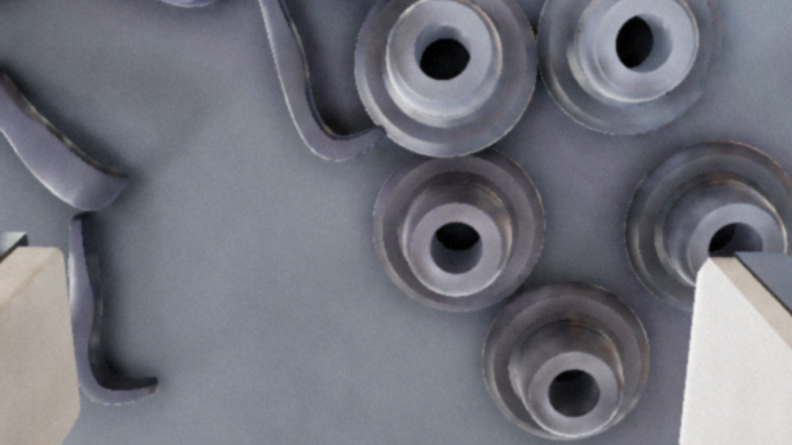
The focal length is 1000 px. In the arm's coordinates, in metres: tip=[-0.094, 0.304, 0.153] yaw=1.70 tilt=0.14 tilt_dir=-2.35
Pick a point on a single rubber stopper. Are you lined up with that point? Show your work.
Single rubber stopper: at (404, 220)
Going straight down, the gripper lands at: (438, 158)
Error right in the picture: about -0.006 m
Error up in the picture: about -0.012 m
Picture right, in the arm's axes = (cos(yaw), sin(yaw)) = (cos(1.70), sin(1.70)) = (-0.129, 0.992)
Picture up, in the arm's axes = (-sin(yaw), cos(yaw)) = (-0.992, -0.129)
Move = error right * picture right + error up * picture up = -0.006 * (-0.129, 0.992) + (-0.012) * (-0.992, -0.129) = (0.013, -0.004) m
Goal = tip + move = (-0.094, 0.304) + (0.013, -0.004) = (-0.081, 0.300) m
Length of the move = sqrt(0.013^2 + (-0.004)^2) = 0.014 m
Lined up (within 0.02 m)? 0.014 < 0.02, so yes
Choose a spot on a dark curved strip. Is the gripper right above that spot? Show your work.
Dark curved strip: at (82, 301)
Going straight down, the gripper lands at: (438, 158)
Error right in the picture: about -0.068 m
Error up in the picture: about -0.030 m
Picture right, in the arm's axes = (cos(yaw), sin(yaw)) = (cos(1.70), sin(1.70)) = (-0.129, 0.992)
Picture up, in the arm's axes = (-sin(yaw), cos(yaw)) = (-0.992, -0.129)
Move = error right * picture right + error up * picture up = -0.068 * (-0.129, 0.992) + (-0.030) * (-0.992, -0.129) = (0.039, -0.064) m
Goal = tip + move = (-0.094, 0.304) + (0.039, -0.064) = (-0.055, 0.240) m
Length of the move = sqrt(0.039^2 + (-0.064)^2) = 0.075 m
Lined up (within 0.02 m)? 0.075 >= 0.02, so no
